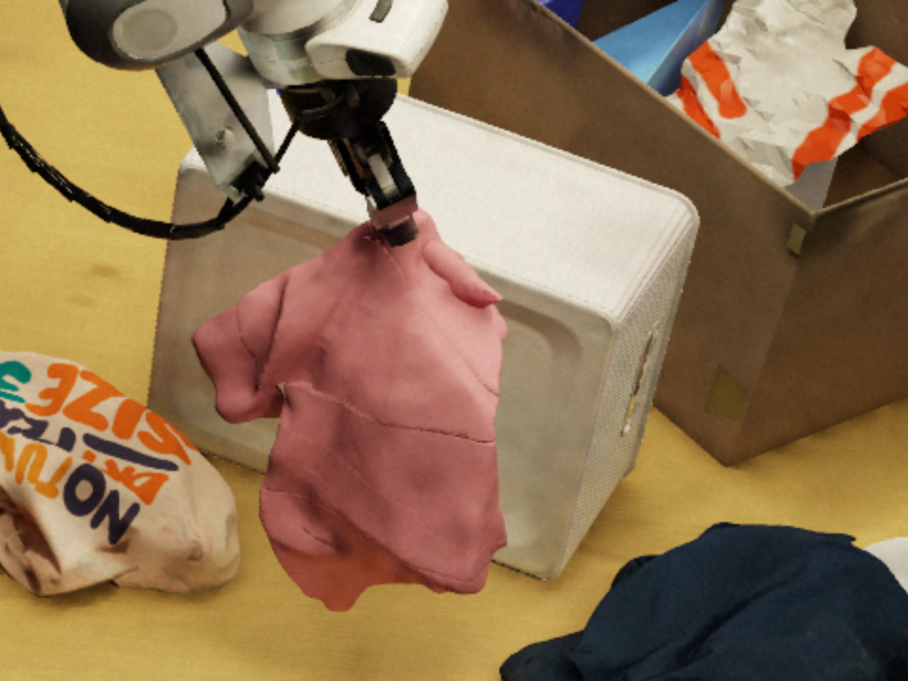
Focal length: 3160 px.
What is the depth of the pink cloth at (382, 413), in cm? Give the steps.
True span ≈ 24.6 cm
Edges: (318, 255), (455, 593)
Apparent span = √((455 - 318)² + (593 - 255)²) = 365 px
Depth = focal length · true span / apparent span = 3160 · 24.6 / 365 = 213.0 cm
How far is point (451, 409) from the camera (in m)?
2.09
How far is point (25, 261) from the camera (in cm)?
270.4
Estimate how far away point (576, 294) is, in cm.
231.7
